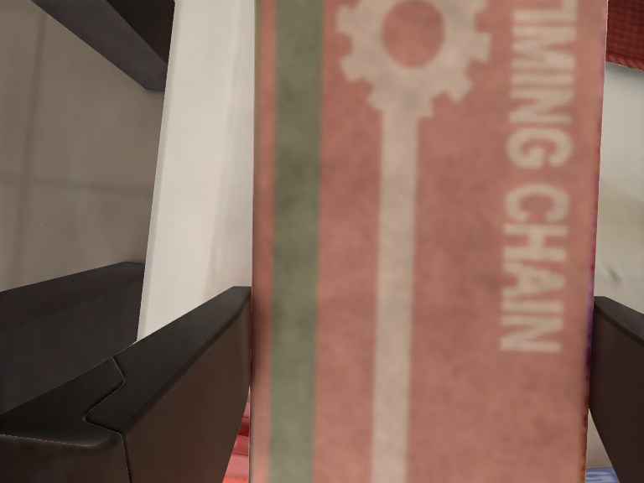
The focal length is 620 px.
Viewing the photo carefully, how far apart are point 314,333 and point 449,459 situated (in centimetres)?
3.1

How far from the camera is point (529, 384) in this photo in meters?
0.10

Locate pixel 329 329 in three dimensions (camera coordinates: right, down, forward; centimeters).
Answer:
(0.1, 1.5, 10.4)

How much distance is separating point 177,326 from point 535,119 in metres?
0.06

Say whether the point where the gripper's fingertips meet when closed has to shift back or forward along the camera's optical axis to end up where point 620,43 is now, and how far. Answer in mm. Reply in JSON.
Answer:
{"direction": "forward", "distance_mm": 81}

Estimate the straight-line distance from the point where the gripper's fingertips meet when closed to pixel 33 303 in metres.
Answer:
0.97

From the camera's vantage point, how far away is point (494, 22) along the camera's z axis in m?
0.10

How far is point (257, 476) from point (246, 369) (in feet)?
0.07

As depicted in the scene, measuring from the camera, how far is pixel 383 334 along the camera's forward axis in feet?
0.34

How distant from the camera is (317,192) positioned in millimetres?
102

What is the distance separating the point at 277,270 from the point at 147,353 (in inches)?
1.17

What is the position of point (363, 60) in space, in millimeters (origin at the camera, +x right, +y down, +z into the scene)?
(7, -29, 100)

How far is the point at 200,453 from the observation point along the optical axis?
0.272ft

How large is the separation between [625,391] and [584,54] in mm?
52

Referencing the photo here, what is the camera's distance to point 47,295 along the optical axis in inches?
41.15

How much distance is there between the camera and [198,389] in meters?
0.08

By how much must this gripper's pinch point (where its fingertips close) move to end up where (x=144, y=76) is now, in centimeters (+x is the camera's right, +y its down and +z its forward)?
(-45.5, -42.3, 143.4)

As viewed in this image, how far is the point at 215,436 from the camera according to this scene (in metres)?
0.09

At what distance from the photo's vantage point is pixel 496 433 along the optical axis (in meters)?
0.10

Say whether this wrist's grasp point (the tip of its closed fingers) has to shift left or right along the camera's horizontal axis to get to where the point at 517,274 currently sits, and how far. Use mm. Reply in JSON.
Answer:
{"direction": "right", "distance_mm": 17}

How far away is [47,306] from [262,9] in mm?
955

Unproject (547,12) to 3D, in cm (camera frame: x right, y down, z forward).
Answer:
(3.5, -3.6, 9.7)
